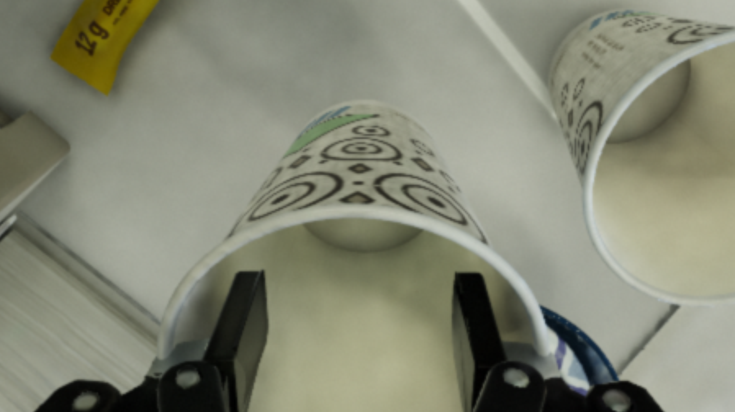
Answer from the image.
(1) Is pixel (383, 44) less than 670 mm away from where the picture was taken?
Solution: Yes.
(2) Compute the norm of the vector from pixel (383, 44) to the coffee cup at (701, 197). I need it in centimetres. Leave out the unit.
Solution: 14.4
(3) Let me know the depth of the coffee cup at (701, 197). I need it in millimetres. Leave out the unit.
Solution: 246
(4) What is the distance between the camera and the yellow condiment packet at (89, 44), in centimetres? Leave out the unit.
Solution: 27.9
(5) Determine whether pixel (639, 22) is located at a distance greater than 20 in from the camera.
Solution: No.
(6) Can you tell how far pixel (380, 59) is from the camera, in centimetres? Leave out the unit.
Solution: 28.9
